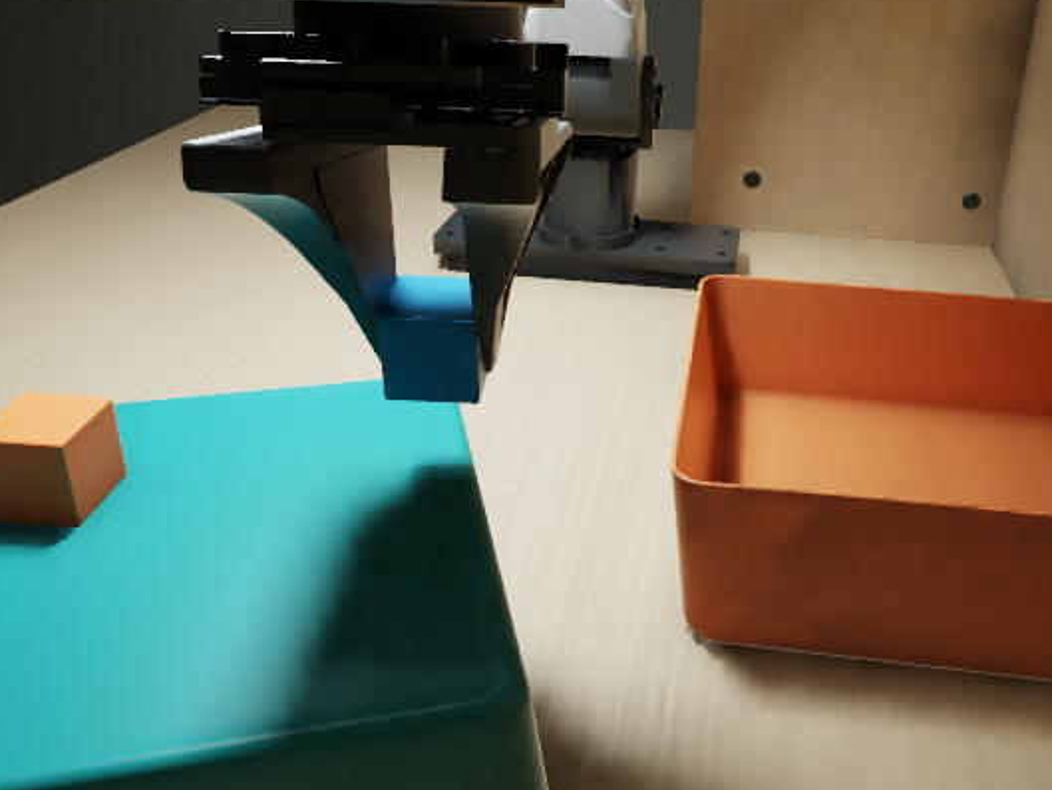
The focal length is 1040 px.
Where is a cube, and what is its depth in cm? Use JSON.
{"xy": [54, 466], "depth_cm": 30.7}
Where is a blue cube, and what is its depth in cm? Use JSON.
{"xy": [434, 353], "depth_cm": 31.4}
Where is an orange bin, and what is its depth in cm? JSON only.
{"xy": [899, 510], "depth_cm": 33.9}
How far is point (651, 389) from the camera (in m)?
0.547
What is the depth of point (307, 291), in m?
0.657
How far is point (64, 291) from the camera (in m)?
0.650
